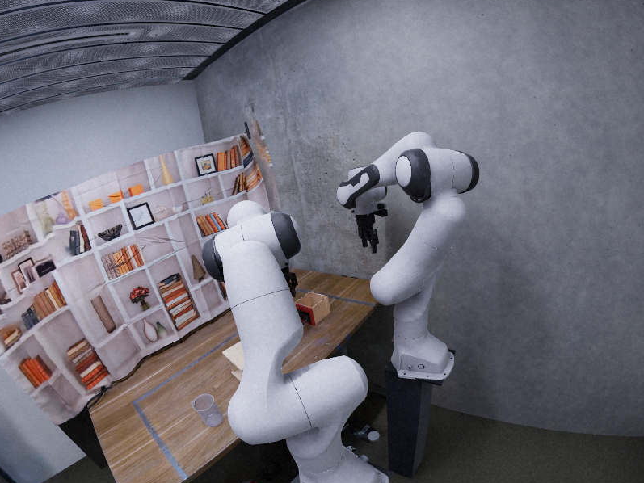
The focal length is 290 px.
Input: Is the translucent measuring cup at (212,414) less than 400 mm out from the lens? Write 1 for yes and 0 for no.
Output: 0
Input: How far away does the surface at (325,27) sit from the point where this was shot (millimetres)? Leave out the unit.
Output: 1147
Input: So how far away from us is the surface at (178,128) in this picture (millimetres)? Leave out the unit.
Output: 1963
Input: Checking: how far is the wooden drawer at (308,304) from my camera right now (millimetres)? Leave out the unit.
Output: 1352
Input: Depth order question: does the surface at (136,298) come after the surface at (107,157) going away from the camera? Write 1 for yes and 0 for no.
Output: 0
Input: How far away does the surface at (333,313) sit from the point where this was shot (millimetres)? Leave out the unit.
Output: 1298
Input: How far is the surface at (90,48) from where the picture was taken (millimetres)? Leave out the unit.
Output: 839
